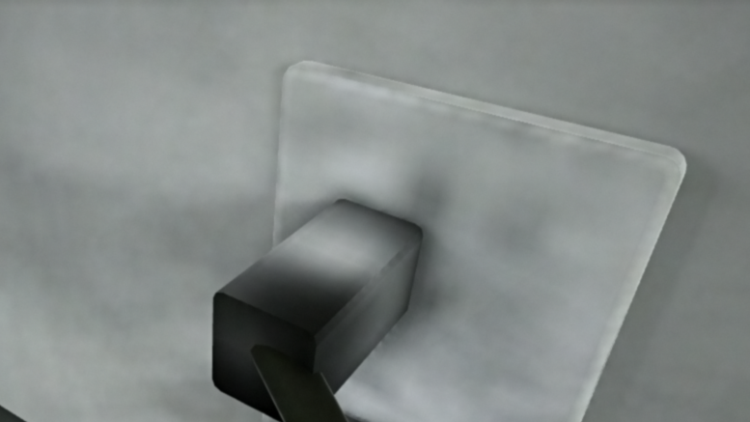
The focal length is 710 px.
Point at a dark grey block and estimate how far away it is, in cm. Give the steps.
Position in the image: (344, 253)
Opposite edges: (217, 387), (421, 231)
Size in pixels = sqrt((421 - 217)^2 + (387 - 231)^2) = 257 px
True size ≈ 4.2 cm
Depth = focal length * true size / size in pixels = 710 * 4.2 / 257 = 11.6 cm
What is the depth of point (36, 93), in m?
0.167
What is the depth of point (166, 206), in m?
0.162
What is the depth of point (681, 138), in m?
0.100
